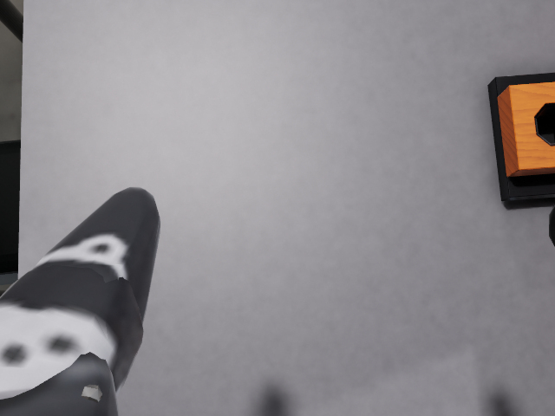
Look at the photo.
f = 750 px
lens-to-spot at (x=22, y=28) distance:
102.2 cm.
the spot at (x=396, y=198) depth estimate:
29.9 cm.
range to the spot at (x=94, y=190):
29.9 cm.
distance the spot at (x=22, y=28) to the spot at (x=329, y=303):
86.4 cm.
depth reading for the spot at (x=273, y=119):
30.3 cm.
